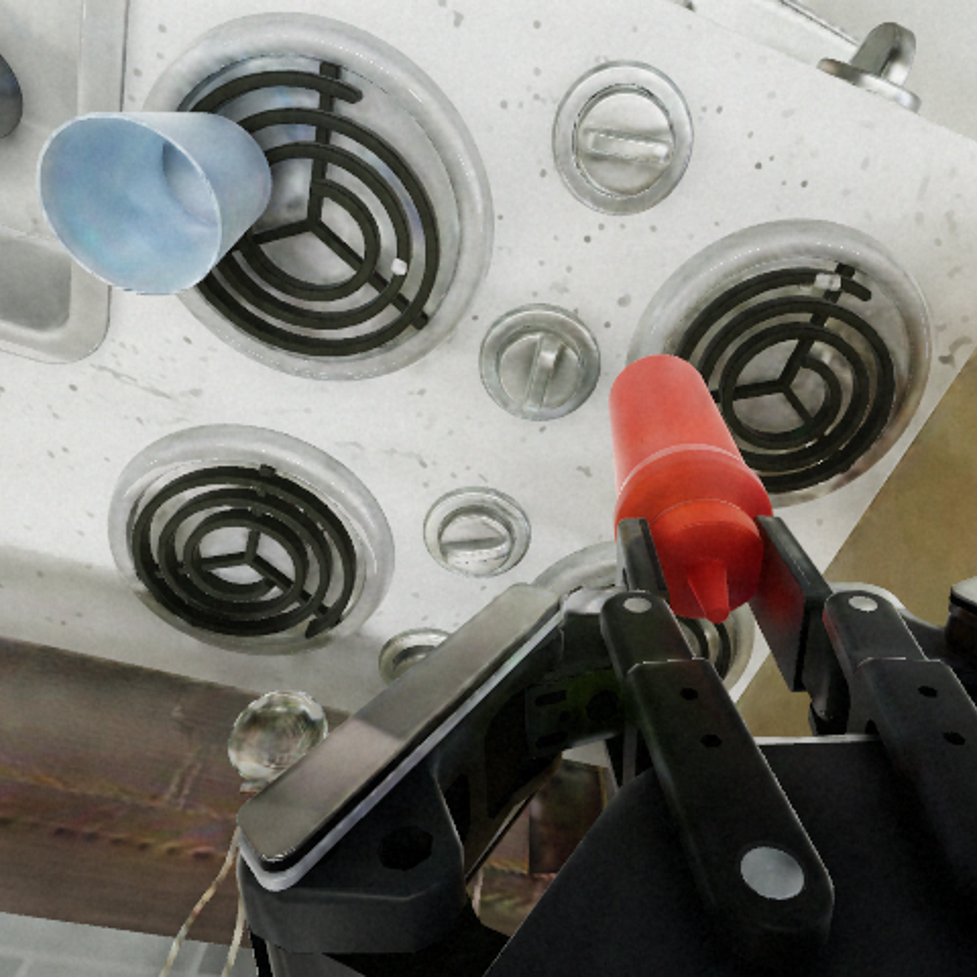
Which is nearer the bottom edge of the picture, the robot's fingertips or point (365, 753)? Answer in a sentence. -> Point (365, 753) is closer to the bottom edge than the robot's fingertips.
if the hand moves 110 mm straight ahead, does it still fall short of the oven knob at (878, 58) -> Yes
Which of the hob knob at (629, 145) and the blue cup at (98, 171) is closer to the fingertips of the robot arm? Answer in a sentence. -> Between the hob knob at (629, 145) and the blue cup at (98, 171), my fingertips are closest to the hob knob.
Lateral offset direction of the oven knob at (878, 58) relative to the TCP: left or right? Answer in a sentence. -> To reach the oven knob at (878, 58), the hand has to go right.
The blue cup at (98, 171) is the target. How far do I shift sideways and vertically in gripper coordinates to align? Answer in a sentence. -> The in-plane displacement from the gripper axis to the blue cup at (98, 171) amounts to 172 mm left and 83 mm up.
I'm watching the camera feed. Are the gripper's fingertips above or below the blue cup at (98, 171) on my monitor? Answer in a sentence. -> The gripper's fingertips appear below the blue cup at (98, 171) in the frame.
